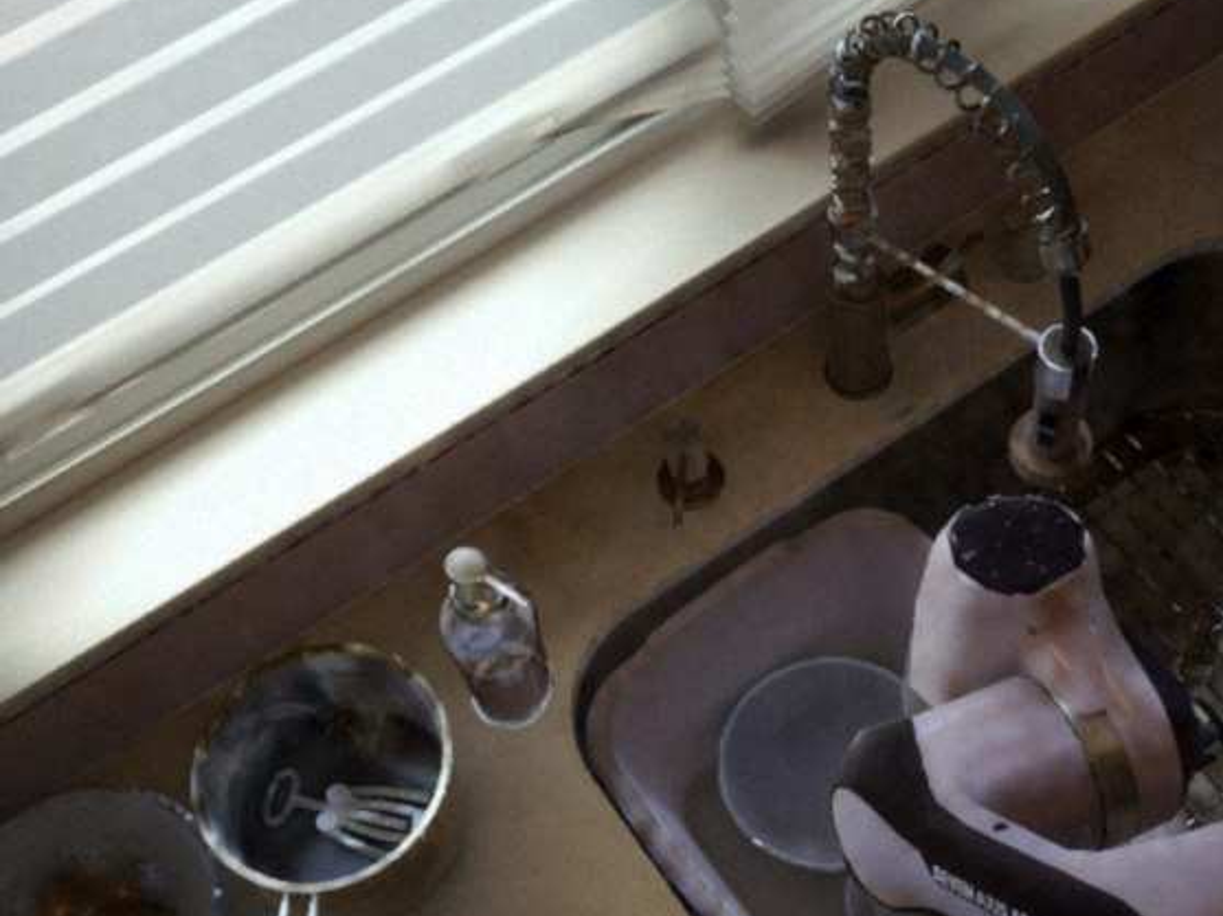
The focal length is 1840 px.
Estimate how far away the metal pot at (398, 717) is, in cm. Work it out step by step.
Physical span: about 16.6 cm
Opposite edges: (219, 856), (463, 787)
Span in the image = sqrt((463 - 219)^2 + (856 - 787)^2) = 254 px
Distance = focal length * physical span / span in the image = 1840 * 16.6 / 254 = 120.3 cm
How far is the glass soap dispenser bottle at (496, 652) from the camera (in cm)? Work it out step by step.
Physical span: about 6.3 cm
Opposite edges: (456, 666), (542, 638)
Span in the image = sqrt((542 - 456)^2 + (666 - 638)^2) = 90 px
Distance = focal length * physical span / span in the image = 1840 * 6.3 / 90 = 128.8 cm
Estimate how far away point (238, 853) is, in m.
1.26
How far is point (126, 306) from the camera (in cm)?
110.8
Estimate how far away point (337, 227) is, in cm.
117.0
